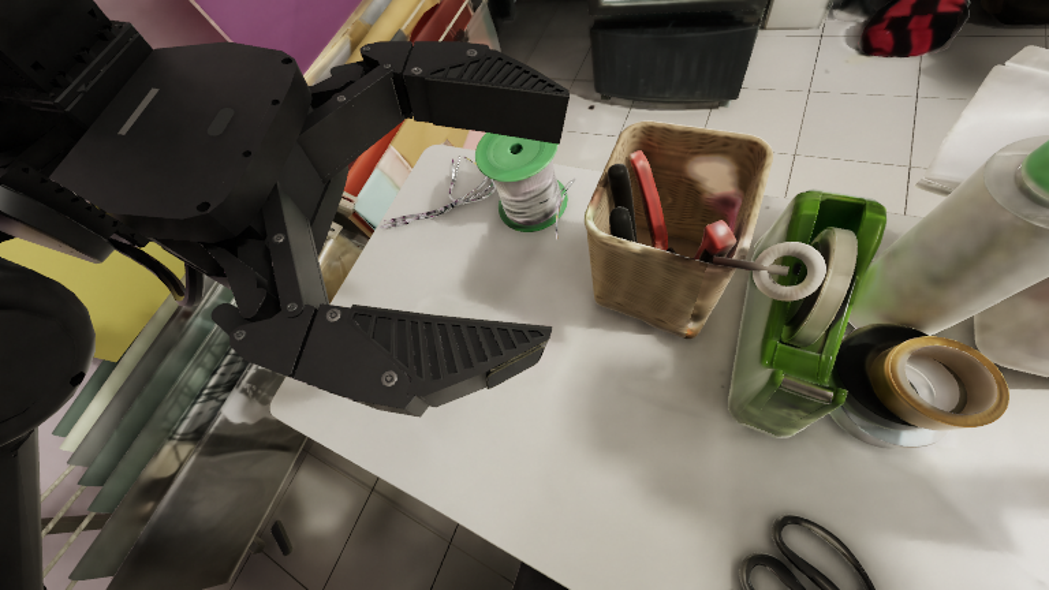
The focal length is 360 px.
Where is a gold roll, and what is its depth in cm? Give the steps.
Pixel: (984, 389)
Edges: (939, 337), (939, 431)
Size in the image = 431 − 337 = 94 px
Real size ≈ 6.8 cm
Depth = focal length × real size / size in the image = 360 × 6.8 / 94 = 26.0 cm
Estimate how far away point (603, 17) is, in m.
1.300
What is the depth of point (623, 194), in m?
0.315
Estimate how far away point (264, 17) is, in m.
0.721
